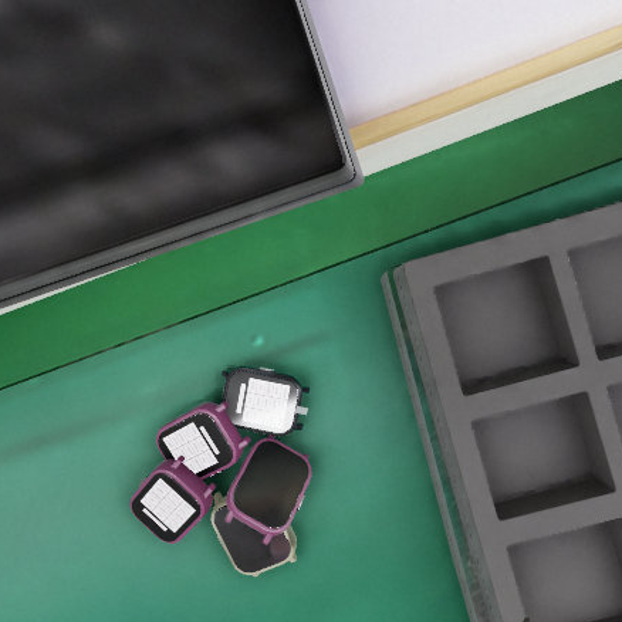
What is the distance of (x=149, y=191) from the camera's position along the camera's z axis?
66mm

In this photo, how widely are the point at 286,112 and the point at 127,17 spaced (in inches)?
0.92

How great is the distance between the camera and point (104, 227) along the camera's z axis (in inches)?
2.60

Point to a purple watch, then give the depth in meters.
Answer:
(176, 511), 0.319 meters

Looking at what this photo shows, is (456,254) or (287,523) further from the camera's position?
(287,523)

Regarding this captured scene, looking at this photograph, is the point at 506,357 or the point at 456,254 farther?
the point at 506,357

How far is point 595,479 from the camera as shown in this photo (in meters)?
0.285

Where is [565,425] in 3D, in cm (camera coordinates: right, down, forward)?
(13.3, 6.0, 28.9)

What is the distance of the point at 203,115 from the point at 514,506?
10.71 inches

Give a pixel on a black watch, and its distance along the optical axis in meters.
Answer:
(274, 399), 0.330 meters

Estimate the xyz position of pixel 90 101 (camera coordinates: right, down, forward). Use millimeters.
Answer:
(-28, -26, 66)

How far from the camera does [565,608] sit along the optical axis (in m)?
0.288

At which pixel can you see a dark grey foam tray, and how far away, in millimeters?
(457, 557), 317 millimeters

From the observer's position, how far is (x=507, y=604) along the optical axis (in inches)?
10.51

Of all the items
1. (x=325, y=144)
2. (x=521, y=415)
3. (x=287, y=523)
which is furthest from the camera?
(x=287, y=523)

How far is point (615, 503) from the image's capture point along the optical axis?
267mm

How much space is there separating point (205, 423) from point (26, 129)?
0.266m

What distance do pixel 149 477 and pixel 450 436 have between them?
0.176 m

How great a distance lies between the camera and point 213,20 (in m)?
0.066

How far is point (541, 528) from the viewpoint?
267 millimetres
